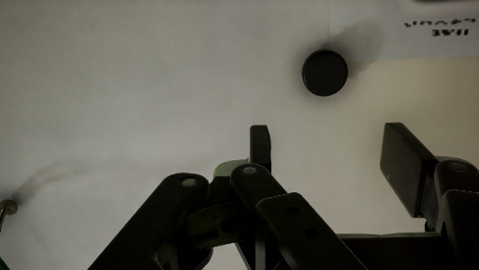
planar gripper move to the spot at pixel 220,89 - left: 5 cm, up: 1 cm
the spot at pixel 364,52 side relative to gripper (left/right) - right
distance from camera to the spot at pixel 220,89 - 20 cm
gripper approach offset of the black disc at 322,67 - 3 cm
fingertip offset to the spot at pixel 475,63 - right: 8 cm, up: 2 cm, forward: 4 cm
